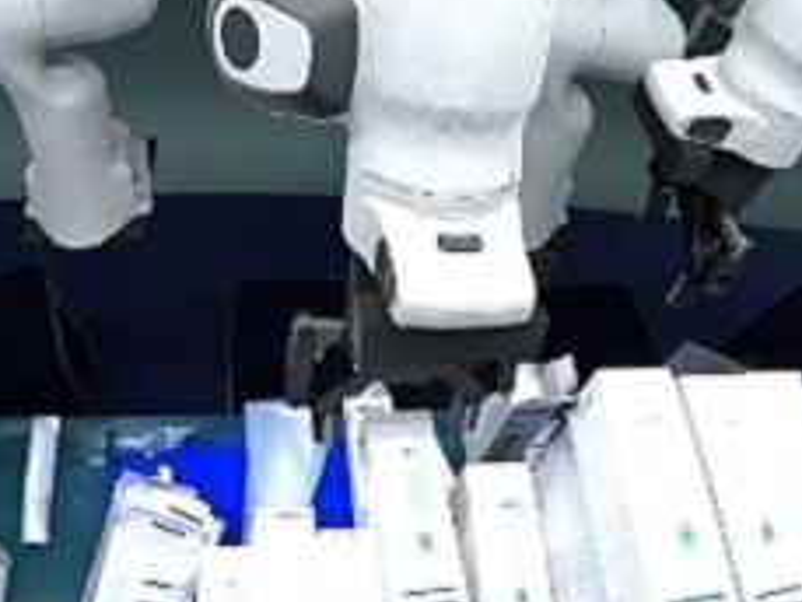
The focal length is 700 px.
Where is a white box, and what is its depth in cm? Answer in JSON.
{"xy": [408, 582], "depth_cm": 42.9}
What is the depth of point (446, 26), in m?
0.26
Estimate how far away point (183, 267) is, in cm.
175.5
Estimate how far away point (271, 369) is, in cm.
114.6
